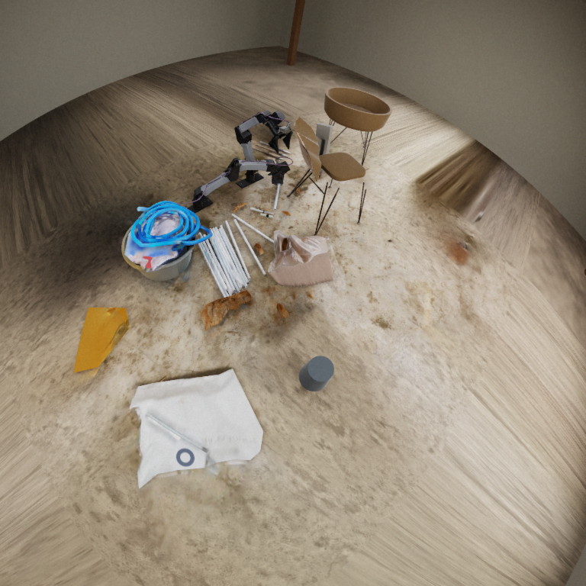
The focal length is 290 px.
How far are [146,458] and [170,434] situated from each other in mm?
176

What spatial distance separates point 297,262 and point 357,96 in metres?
1.82

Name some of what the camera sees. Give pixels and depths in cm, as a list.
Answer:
- white sack [233, 433]: 117.7 cm
- orange cardboard [101, 323]: 132.2 cm
- brown chair [337, 161]: 163.5 cm
- grey basin [181, 264]: 146.8 cm
- blue hose coil [150, 221]: 137.7 cm

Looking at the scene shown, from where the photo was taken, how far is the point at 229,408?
48.50 inches

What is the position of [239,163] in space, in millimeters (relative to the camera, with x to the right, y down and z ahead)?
(-326, -784, 1607)

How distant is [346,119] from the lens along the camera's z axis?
75.56 inches

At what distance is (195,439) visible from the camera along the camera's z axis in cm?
113.6

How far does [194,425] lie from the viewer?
1.17 m

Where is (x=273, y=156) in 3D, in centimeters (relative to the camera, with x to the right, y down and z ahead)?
(-16.3, -113.9, 222.3)

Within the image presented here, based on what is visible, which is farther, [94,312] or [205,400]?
[94,312]

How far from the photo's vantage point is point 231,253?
5.427 feet

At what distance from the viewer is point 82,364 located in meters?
1.19

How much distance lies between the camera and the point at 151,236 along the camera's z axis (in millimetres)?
1349

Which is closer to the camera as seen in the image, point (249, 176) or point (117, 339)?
point (117, 339)

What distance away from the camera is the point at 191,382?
1.26 meters

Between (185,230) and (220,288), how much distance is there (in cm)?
36.4

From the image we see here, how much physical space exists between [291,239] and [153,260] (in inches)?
29.98

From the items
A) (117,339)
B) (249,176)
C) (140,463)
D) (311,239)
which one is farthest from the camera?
(249,176)
